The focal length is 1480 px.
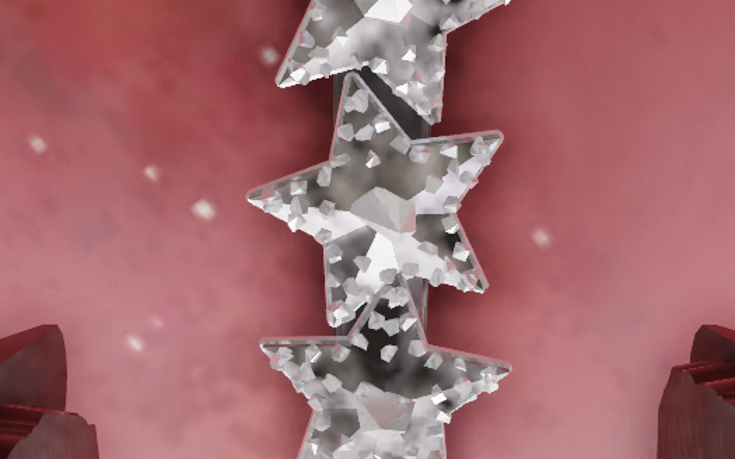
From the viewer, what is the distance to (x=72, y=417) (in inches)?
3.63

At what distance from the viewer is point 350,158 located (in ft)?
0.346

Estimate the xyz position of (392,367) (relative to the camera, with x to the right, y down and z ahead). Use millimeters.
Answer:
(2, 10, 109)

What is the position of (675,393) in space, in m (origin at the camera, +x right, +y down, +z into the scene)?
(0.020, 0.011, 0.099)

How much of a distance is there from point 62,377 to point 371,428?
23mm

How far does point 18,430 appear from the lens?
8.0 centimetres

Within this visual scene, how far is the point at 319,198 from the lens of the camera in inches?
4.17

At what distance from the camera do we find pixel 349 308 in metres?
0.108

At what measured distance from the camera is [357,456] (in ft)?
0.367

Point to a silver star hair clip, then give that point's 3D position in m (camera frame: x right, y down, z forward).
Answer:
[370, 379], at (0.000, 0.011, 0.110)

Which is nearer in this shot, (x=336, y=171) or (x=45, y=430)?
(x=45, y=430)

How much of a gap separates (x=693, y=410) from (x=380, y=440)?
0.027 metres

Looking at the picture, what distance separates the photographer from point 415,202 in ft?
0.346

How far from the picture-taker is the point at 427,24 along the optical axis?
10.4 centimetres
